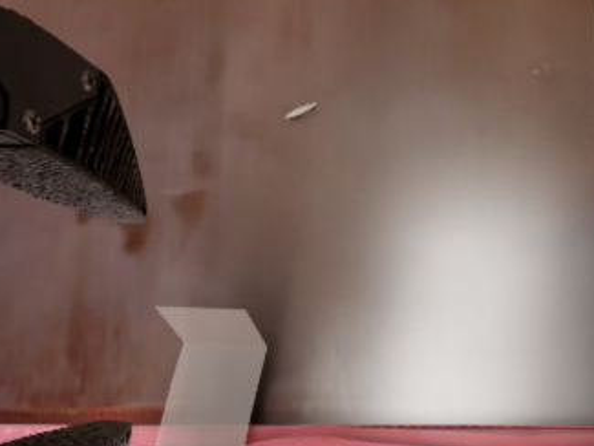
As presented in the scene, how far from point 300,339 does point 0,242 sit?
0.653ft

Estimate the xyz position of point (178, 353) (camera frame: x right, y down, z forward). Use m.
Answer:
(-0.065, 0.073, 0.352)

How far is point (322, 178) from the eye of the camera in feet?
1.197

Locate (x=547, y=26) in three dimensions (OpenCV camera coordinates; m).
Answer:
(0.143, -0.110, 0.361)

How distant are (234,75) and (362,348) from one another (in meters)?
0.185

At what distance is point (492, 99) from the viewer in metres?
0.355

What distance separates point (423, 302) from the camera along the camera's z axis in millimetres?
327

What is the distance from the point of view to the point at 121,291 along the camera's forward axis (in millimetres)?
373

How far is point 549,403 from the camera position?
0.295 meters

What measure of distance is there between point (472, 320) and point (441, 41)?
0.165 m

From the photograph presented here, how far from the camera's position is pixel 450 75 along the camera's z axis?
14.40 inches

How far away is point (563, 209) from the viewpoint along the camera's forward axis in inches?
12.79

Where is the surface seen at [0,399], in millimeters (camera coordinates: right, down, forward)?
(-168, 102, 369)

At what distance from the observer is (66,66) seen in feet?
0.477

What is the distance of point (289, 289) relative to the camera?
0.348 metres

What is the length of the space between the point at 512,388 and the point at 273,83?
0.735ft
